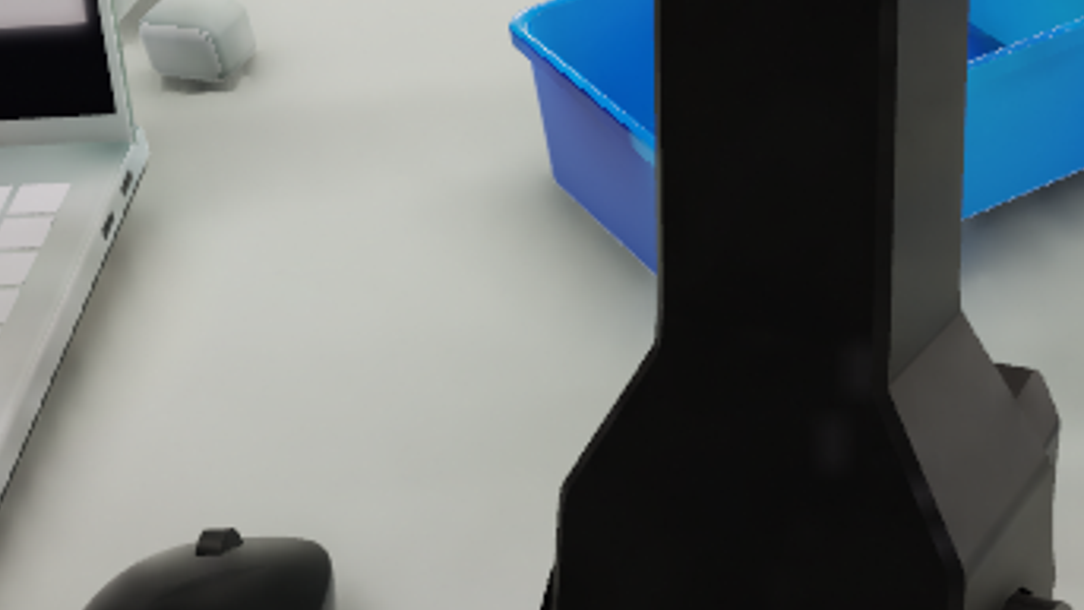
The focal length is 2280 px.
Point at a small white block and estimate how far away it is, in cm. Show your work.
Location: (213, 30)
Endpoints: (139, 36), (255, 36)
Apparent span = 255 - 139 = 116 px
Real span: about 4.0 cm
Distance from the camera = focal length * real span / apparent span = 2280 * 4.0 / 116 = 78.6 cm
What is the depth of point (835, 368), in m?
0.340
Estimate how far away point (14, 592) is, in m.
0.581
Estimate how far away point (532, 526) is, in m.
0.583
